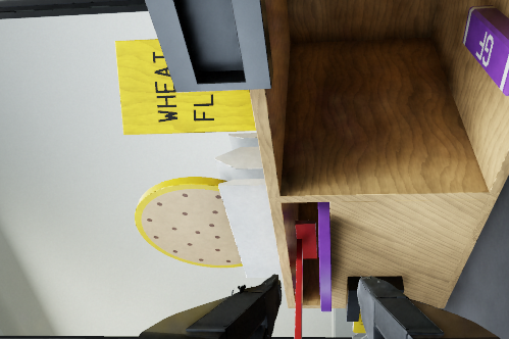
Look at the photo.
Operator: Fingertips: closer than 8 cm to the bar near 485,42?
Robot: No.
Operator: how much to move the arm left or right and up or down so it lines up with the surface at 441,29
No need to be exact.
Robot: Right 9 cm / up 10 cm.
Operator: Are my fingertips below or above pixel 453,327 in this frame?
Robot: Above.
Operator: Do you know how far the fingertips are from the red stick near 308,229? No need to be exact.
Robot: 12 cm.
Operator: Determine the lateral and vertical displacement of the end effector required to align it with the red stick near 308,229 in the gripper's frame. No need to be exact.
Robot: Left 1 cm / down 3 cm.
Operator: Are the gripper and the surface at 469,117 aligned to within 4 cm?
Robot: No.
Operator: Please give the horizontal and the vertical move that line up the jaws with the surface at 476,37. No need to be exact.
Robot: Right 7 cm / up 9 cm.
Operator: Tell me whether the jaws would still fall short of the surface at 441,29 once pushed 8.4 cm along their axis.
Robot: Yes.
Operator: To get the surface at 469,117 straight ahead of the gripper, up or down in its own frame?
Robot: Up.
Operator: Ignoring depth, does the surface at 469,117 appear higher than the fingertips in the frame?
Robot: Yes.
